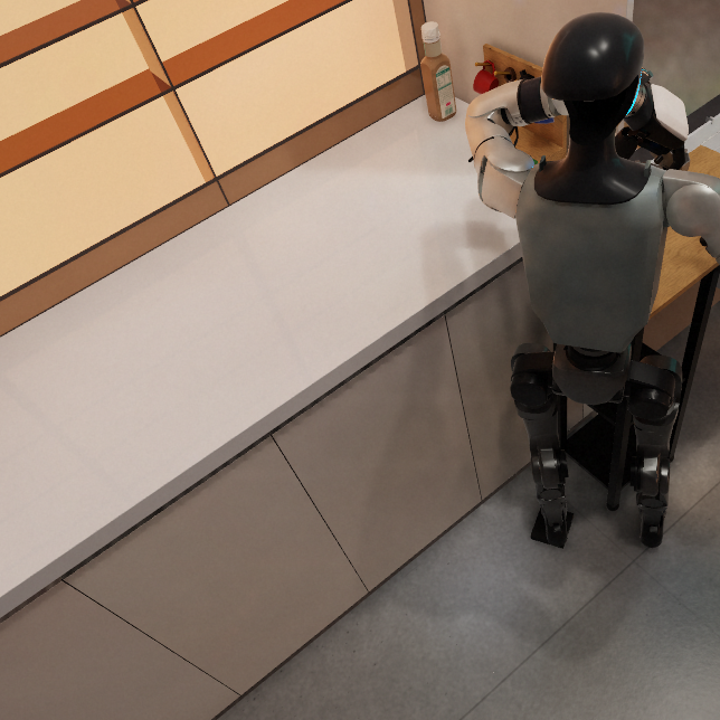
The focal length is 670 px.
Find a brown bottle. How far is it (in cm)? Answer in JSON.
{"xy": [445, 100], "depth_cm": 153.6}
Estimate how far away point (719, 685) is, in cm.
156.1
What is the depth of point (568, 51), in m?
0.769
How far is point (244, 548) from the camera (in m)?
1.325
